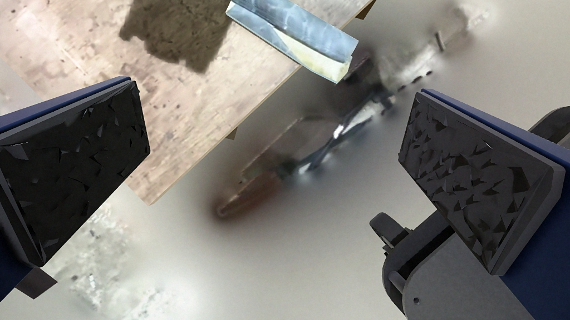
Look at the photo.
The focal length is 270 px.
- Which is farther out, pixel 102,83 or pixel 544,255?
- pixel 102,83
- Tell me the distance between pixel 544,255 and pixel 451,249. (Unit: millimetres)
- about 446 millimetres
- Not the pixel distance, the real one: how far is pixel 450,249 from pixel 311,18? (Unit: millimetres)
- about 390 millimetres
